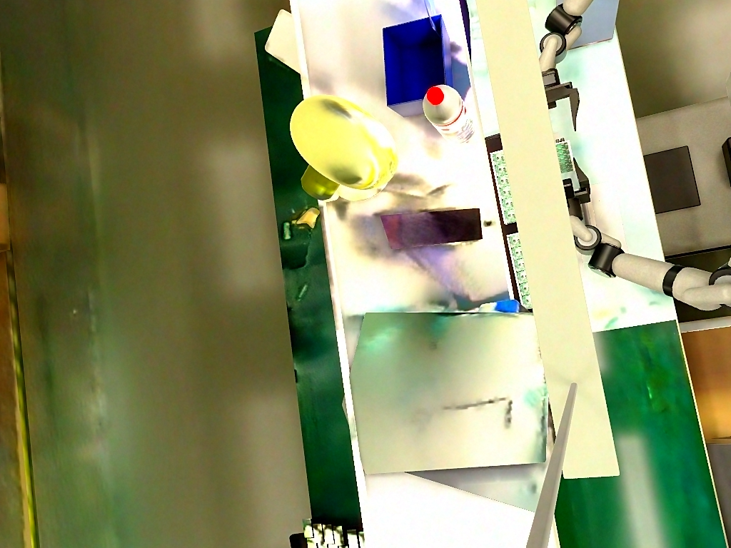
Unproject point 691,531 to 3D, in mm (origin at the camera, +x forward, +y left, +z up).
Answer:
(1378, -759, -600)

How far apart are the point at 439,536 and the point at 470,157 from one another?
0.75 m

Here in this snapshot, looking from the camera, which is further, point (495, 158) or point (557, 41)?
point (495, 158)

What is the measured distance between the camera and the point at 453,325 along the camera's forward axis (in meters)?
1.17

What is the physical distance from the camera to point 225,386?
8.943 feet

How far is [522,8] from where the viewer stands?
84.0cm

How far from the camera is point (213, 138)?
2822mm

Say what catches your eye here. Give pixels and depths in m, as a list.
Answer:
- bottle (460, 126): 1.094 m
- yellow rounded disc (330, 125): 1.054 m
- dark rectangular slab (425, 231): 1.205 m
- blue bin (420, 70): 1.227 m

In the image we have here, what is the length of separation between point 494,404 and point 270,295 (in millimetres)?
1686

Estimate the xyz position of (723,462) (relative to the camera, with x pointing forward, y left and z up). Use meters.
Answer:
(1.424, -0.862, -0.453)

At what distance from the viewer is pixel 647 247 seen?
4.734ft

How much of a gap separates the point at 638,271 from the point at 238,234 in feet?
6.34

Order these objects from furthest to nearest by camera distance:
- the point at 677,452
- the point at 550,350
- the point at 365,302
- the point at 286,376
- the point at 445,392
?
the point at 286,376 > the point at 677,452 > the point at 365,302 > the point at 445,392 > the point at 550,350

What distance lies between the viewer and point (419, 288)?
1207 mm

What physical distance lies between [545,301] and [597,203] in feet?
2.58

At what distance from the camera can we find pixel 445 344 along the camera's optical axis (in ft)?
3.85

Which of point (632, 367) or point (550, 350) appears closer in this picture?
point (550, 350)

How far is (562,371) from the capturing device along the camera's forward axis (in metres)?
0.80
